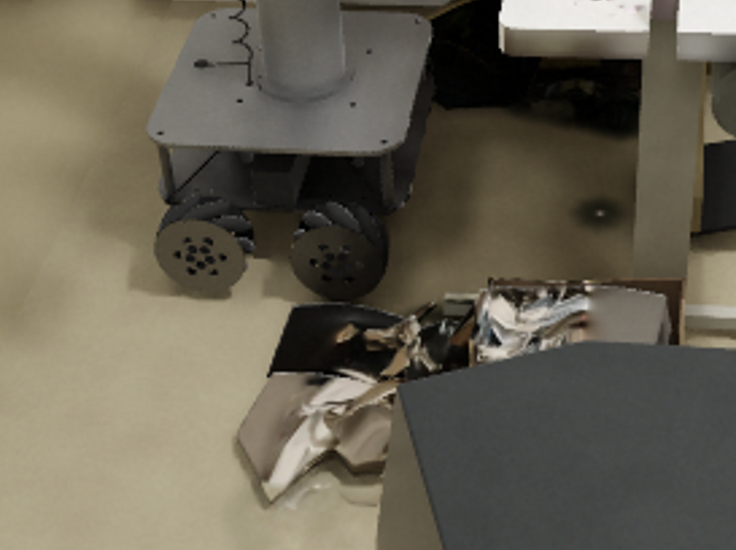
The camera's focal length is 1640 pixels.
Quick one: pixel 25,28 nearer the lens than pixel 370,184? Nope.
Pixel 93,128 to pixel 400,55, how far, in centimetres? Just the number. 80
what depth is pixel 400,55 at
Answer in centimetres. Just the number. 321
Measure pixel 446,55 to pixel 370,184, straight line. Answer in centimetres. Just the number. 58
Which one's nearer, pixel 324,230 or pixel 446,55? pixel 324,230
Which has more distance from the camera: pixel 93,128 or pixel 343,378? pixel 93,128
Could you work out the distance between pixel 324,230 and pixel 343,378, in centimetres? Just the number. 29
